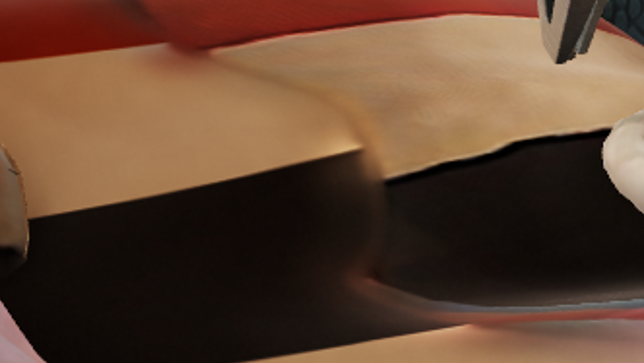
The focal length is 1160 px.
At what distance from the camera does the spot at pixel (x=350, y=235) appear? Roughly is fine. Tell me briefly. About 14 inches from the camera.
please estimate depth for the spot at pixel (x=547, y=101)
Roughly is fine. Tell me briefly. Depth: 15 inches.
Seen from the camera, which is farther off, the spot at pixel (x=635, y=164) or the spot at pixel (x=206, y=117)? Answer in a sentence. I'd go with the spot at pixel (x=206, y=117).
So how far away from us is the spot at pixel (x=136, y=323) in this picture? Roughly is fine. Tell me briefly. Roughly 12 inches from the viewpoint.
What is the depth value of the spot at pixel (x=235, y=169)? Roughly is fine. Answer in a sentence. That's 14 inches.
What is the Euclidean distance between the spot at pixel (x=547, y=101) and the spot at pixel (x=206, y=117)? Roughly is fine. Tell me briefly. Roughly 5 inches in a straight line.
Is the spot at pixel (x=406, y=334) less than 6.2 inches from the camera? No.
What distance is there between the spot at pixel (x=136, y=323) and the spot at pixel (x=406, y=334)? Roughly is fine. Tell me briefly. About 3 inches apart.
